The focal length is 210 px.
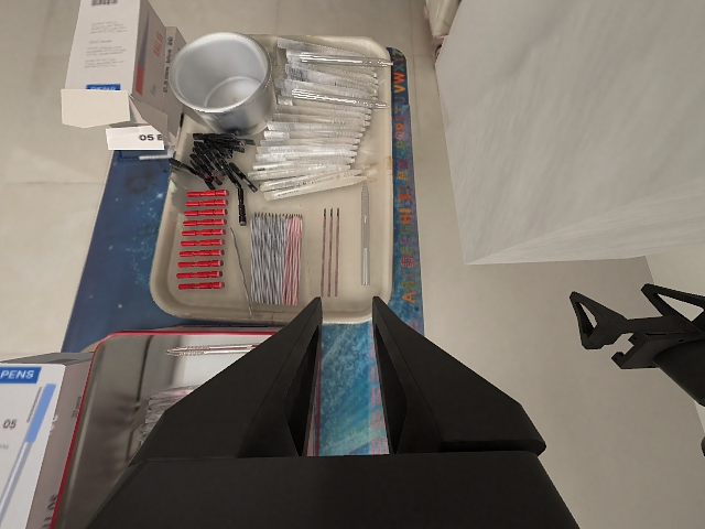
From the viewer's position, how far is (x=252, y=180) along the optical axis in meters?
0.263

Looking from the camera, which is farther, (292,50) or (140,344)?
(292,50)

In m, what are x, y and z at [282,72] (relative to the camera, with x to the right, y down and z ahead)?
(-0.099, -0.273, 0.300)

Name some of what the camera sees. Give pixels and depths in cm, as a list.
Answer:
- clear tube (364, 208): 24.9 cm
- silver round pot (245, 95): 28.9 cm
- beige tray (198, 305): 22.6 cm
- white pen boxes (119, 67): 21.6 cm

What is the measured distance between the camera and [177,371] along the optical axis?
220 mm

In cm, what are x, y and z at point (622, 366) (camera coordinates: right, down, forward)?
(33.9, 12.8, 26.4)

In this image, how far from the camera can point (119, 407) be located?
187 millimetres

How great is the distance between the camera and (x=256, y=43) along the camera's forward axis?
246 mm

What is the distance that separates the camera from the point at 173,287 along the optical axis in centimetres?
23.6

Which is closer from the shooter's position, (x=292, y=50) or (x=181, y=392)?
(x=181, y=392)

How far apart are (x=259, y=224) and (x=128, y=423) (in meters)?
0.224

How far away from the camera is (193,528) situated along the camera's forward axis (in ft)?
0.098

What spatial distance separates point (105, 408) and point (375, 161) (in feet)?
1.174

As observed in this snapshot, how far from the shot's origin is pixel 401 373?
0.060 m

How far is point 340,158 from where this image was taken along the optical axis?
26.2 cm

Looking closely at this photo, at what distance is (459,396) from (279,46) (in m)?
0.434

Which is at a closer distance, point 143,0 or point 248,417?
point 248,417

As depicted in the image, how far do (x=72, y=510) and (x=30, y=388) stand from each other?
9.6cm
